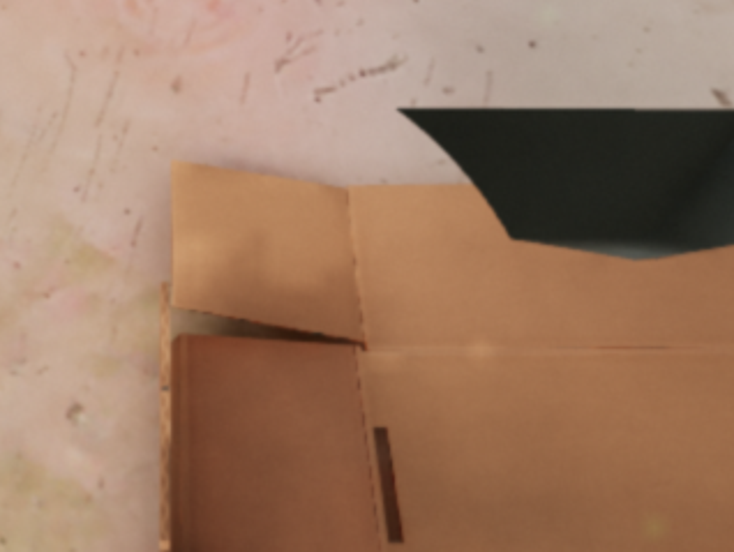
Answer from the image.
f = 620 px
At what distance from the camera does pixel (183,382) appear?
A: 5.7 cm
B: 2.7 cm
C: 12.1 cm
D: 25.9 cm
C
Tell me the distance from the viewpoint to pixel (368,322).
A: 14.8 cm
B: 8.4 cm
A
As seen in the photo, which lies farther from the camera: pixel (195,19) or pixel (195,396)?
A: pixel (195,19)
B: pixel (195,396)
A
what depth is pixel (370,234) at
A: 15.4 cm
B: 22.2 cm
A
Please report the distance between the lens and pixel (368,308).
A: 25.0 cm
B: 14.9 cm
B
What's the depth to pixel (469,393)?
A: 25.5 cm
B: 14.9 cm
B
What's the straight distance from pixel (195,19) over to pixel (195,396)?
A: 10.5 cm
B: 5.4 cm
A
So how far is pixel (368,322) from pixel (370,234)?
A: 2.1 cm
B: 0.5 cm
C: 1.1 cm
A
